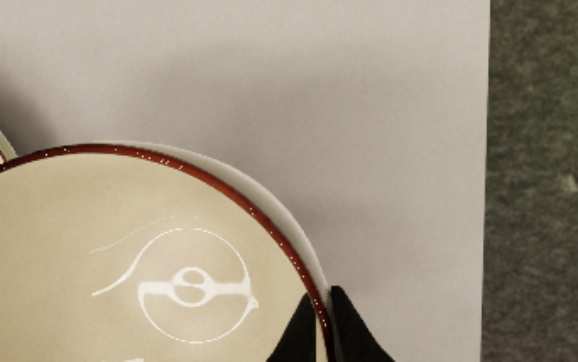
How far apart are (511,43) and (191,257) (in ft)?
2.630

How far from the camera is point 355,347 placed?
2.83 inches

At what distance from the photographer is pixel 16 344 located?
133mm

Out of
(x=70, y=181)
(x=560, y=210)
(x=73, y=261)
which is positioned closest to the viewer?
(x=70, y=181)

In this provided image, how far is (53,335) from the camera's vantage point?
14.1 cm

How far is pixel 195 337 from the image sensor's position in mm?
151

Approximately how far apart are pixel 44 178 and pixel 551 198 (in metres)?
0.868

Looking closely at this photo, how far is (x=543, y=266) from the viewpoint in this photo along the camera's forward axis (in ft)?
2.435

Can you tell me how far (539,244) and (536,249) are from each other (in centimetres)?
1.3

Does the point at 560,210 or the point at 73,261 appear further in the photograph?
the point at 560,210

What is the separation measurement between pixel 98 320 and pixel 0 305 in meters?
0.032

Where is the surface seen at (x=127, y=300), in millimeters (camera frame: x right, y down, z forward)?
(-62, 46, 153)

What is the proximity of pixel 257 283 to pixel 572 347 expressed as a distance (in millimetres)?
920

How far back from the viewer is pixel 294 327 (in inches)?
3.41

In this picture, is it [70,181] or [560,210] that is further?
[560,210]

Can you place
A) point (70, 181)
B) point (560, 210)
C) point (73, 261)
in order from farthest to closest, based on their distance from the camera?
point (560, 210)
point (73, 261)
point (70, 181)

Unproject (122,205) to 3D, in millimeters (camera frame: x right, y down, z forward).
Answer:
(-59, 9, 140)

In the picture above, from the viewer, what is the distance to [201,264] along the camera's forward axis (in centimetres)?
14.7

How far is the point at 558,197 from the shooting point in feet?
2.371

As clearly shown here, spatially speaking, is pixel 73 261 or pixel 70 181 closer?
pixel 70 181

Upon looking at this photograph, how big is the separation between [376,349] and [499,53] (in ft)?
2.674

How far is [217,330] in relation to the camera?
0.150 metres

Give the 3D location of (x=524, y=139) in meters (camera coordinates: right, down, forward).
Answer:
(0.485, -0.085, 0.722)
